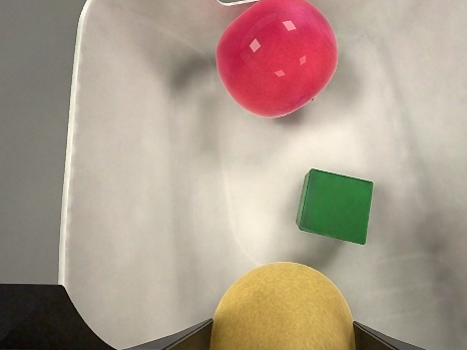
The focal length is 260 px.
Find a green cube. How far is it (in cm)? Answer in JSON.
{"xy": [338, 197], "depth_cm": 16.0}
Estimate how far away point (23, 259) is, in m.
0.201
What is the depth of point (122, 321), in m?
0.128
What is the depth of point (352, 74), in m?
0.224
